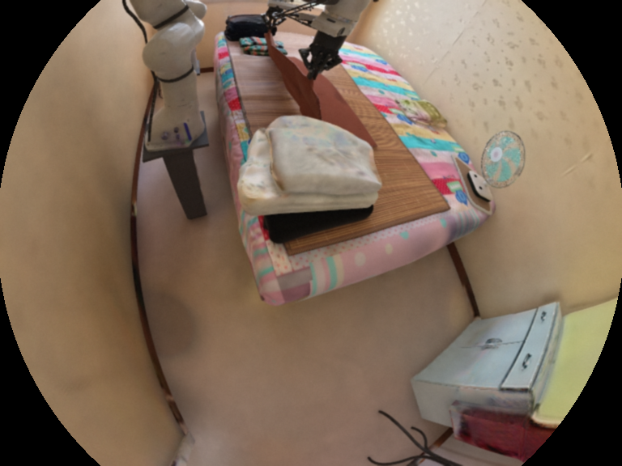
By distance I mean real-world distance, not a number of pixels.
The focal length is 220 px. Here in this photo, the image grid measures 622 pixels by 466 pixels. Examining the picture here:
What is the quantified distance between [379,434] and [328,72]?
7.322 feet

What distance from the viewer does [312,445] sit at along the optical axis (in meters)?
0.74

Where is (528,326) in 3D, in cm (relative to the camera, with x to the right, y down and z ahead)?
(126.1, 54.2, 71.0)

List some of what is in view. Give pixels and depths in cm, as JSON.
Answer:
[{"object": "folded white sweatshirt", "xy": [295, 169], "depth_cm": 41.1}, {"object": "brown board", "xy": [460, 167], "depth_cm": 107.3}]

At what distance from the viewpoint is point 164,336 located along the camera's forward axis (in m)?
0.79

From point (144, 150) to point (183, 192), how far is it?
0.31 metres

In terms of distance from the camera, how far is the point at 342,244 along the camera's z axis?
2.020ft

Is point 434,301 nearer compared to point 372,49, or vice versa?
point 434,301

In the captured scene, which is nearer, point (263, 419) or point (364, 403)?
point (263, 419)

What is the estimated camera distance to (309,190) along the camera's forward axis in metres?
0.46

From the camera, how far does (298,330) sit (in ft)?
3.28

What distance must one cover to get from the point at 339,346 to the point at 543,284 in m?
1.41

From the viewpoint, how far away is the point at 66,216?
0.34 metres

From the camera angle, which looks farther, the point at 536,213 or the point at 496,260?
the point at 496,260

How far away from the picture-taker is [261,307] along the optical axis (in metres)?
0.99

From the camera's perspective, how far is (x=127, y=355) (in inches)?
19.79

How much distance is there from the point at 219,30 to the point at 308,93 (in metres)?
1.80

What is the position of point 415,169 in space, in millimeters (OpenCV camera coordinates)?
(476, -291, 882)
